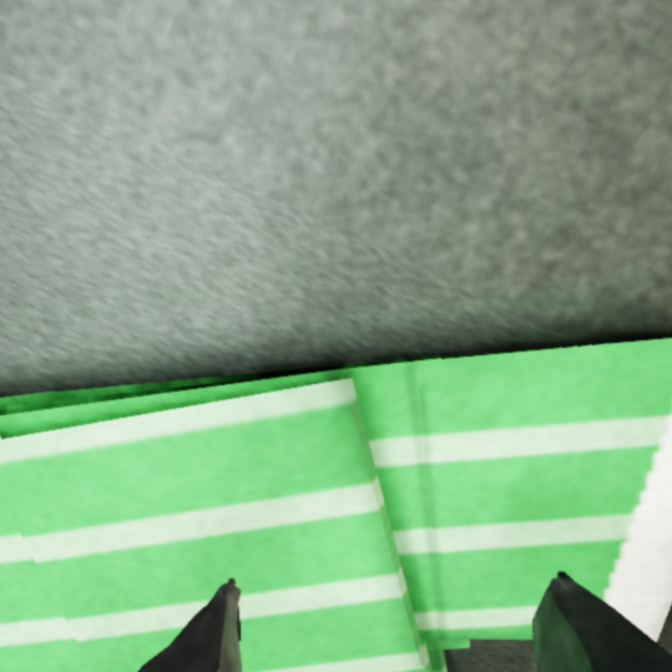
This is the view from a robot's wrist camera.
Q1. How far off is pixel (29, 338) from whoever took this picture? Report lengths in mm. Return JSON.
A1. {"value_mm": 159}

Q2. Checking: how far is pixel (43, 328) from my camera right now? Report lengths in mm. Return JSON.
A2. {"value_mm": 157}

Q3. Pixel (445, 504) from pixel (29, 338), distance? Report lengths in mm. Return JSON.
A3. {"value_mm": 96}

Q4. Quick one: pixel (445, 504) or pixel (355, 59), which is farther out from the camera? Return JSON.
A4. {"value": "pixel (445, 504)"}

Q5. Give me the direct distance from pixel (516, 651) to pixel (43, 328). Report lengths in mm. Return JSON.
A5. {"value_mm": 145}

